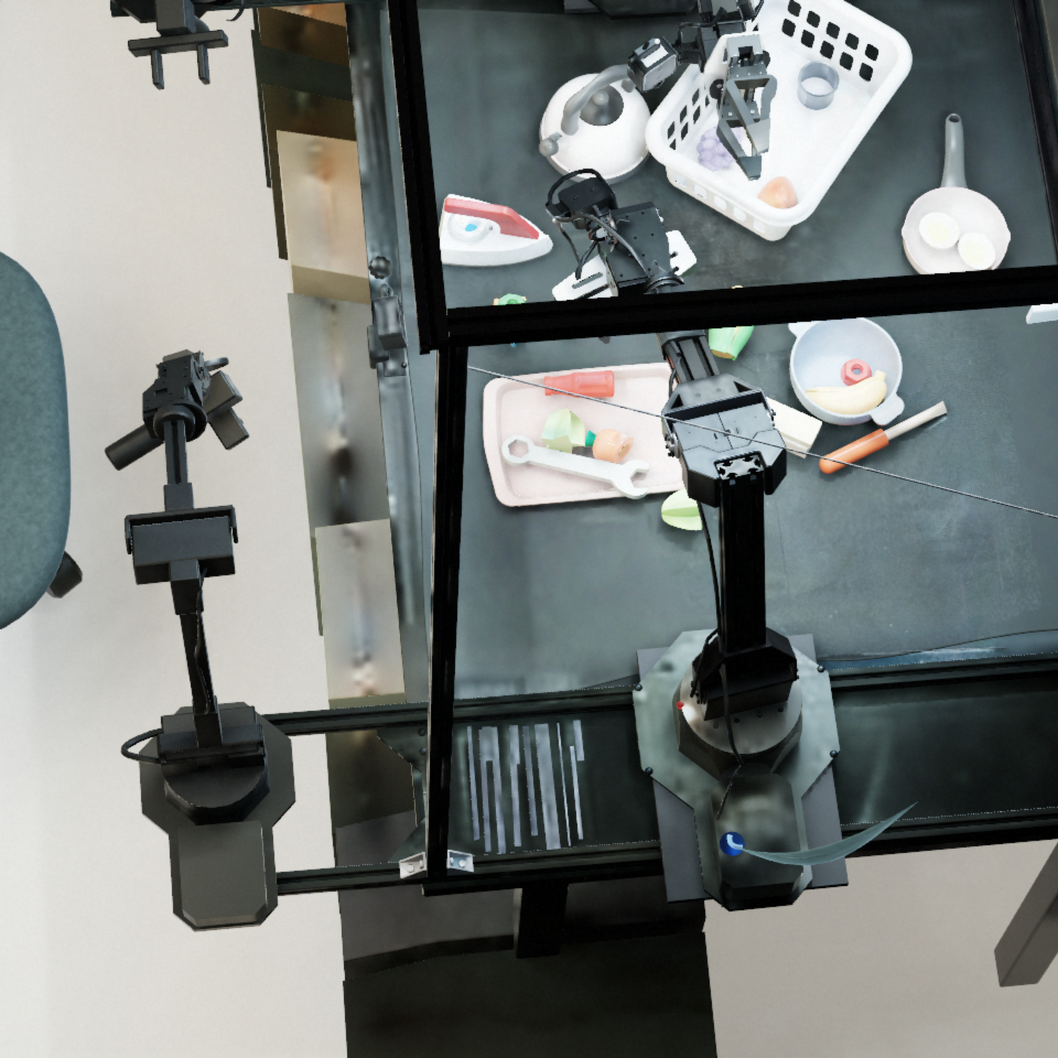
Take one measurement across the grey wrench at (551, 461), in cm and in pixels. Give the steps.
Actual span ≈ 14.0 cm
Edge pixels: (501, 451), (631, 478)
Apparent span = √((631 - 501)² + (478 - 451)²) = 133 px
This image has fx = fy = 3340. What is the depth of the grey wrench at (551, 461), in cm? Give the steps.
Distance from the camera = focal length × actual span / apparent span = 3340 × 14.0 / 133 = 351.6 cm
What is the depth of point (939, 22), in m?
3.783
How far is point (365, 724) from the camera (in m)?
3.398
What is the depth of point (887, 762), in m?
3.445
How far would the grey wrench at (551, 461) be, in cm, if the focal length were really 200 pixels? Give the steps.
Distance from the camera = focal length × actual span / apparent span = 200 × 14.0 / 133 = 21.1 cm
